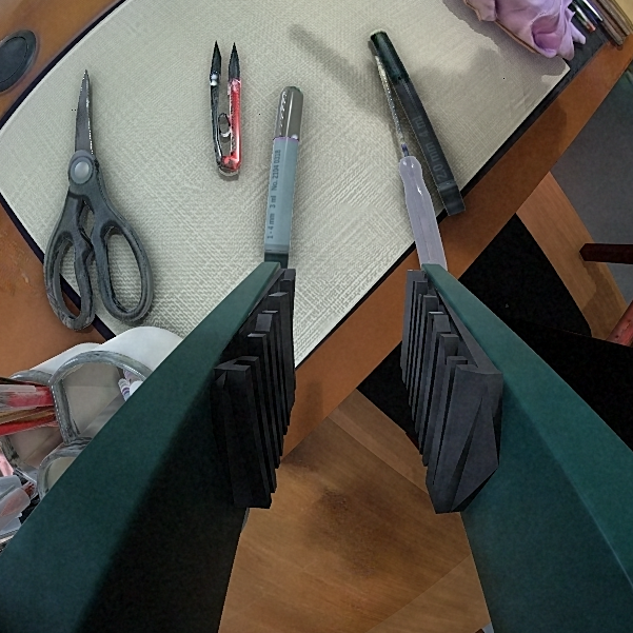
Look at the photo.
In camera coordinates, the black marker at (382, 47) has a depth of 21.1 cm.
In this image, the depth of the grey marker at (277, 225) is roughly 21.9 cm.
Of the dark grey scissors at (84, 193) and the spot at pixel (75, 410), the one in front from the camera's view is the spot at pixel (75, 410).
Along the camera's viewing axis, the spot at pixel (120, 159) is 21.6 cm out.
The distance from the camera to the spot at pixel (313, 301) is 24.7 cm.
